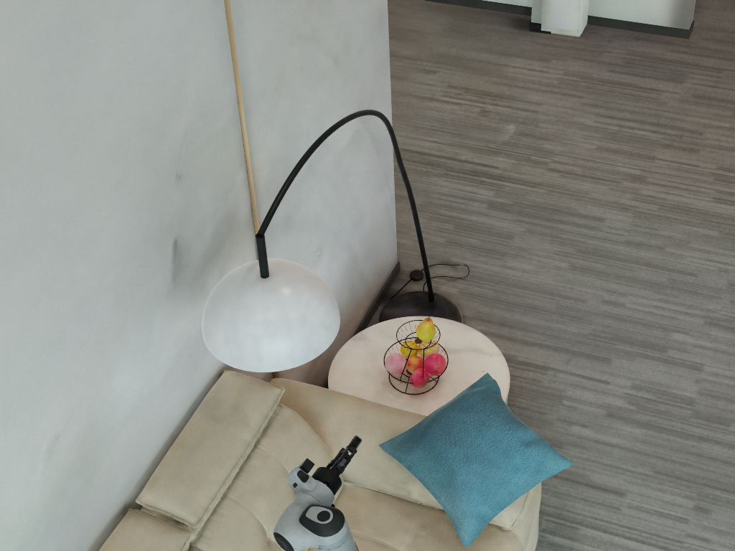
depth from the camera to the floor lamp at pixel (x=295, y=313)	3.12 m.
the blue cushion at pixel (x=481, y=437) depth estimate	3.66 m.
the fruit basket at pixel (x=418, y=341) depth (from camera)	4.24 m.
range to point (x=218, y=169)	3.49 m.
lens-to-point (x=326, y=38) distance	4.03 m.
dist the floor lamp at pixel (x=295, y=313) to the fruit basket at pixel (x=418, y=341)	1.19 m.
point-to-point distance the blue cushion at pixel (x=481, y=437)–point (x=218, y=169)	1.14 m.
